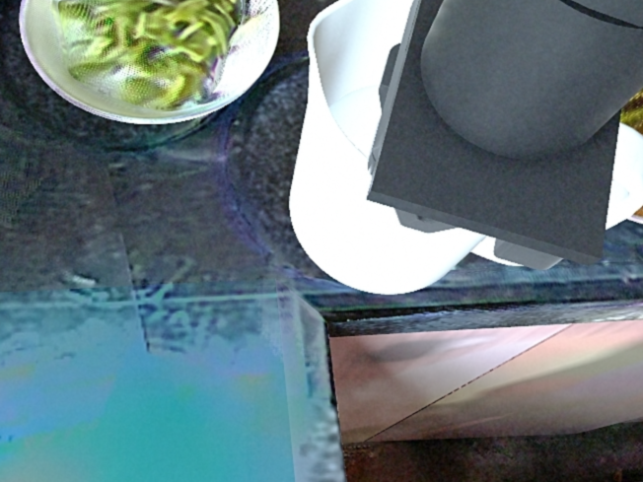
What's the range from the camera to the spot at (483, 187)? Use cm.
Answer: 18.8
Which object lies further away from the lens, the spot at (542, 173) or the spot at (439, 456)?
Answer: spot at (439, 456)
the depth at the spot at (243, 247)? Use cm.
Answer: 42.0
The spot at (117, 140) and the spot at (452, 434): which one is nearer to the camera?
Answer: spot at (117, 140)
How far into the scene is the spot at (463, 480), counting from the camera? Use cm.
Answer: 114.9
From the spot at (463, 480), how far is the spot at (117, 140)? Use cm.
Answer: 94.9
